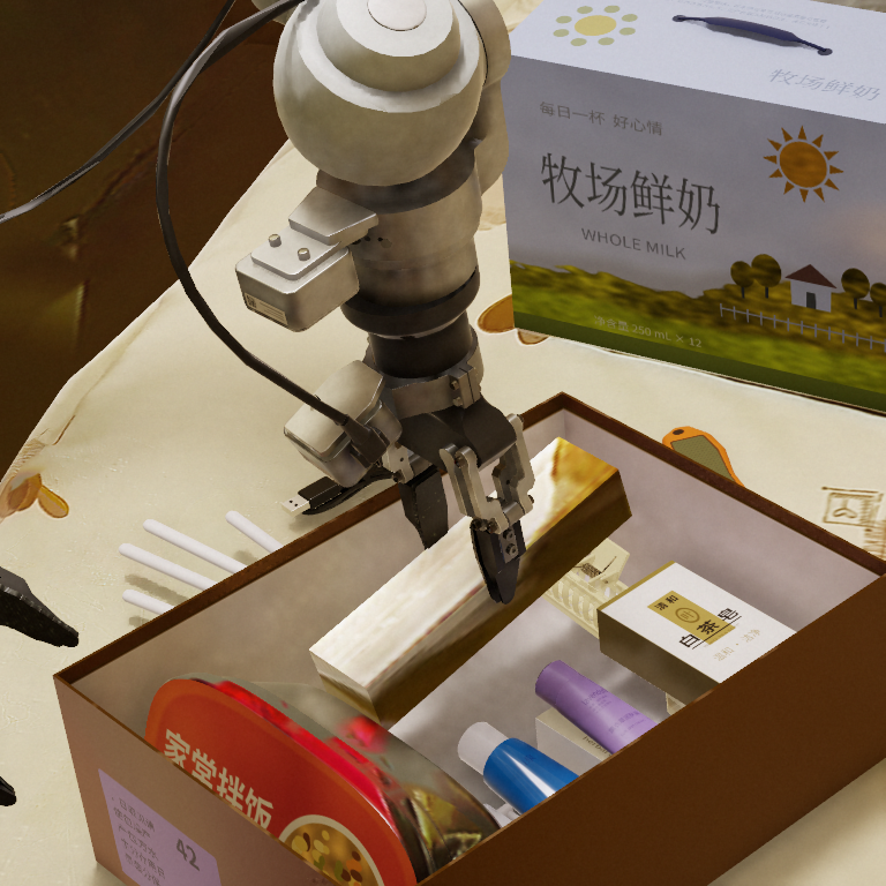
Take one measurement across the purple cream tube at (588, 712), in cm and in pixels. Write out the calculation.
Real span ≈ 2.5 cm
Endpoints: (579, 727), (605, 688)
Span in pixels = √((605 - 579)² + (727 - 688)²) = 47 px
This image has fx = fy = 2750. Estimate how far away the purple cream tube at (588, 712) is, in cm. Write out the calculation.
Distance = focal length · real span / span in pixels = 2750 · 2.5 / 47 = 146.3 cm
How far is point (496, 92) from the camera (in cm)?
128.2
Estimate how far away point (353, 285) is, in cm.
125.8
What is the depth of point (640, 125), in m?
1.65
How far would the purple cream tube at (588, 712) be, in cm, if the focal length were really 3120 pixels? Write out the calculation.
Distance = focal length · real span / span in pixels = 3120 · 2.5 / 47 = 166.0 cm
